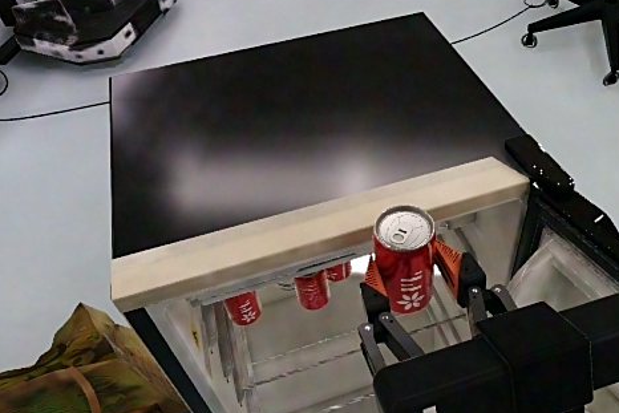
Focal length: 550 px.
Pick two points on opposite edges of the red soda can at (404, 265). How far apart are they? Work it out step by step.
Physical span ≈ 10.7 cm
Edges: (404, 204), (404, 313)
Apparent span = 313 − 204 = 109 px
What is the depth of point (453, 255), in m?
0.491
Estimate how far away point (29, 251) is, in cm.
161.3
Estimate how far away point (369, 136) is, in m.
0.645
